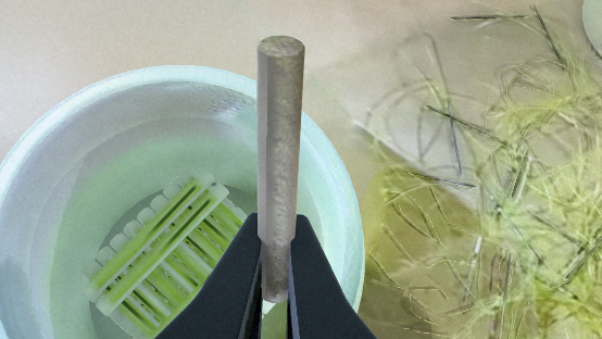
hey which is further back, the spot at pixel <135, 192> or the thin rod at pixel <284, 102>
The spot at pixel <135, 192>.
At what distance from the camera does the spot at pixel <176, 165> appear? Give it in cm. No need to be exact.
25 centimetres.
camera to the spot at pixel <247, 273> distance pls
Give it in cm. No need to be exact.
8 centimetres.
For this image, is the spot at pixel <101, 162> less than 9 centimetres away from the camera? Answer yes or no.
No.
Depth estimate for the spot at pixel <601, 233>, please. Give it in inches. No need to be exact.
11 inches.
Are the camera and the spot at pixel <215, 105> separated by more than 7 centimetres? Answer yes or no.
Yes.
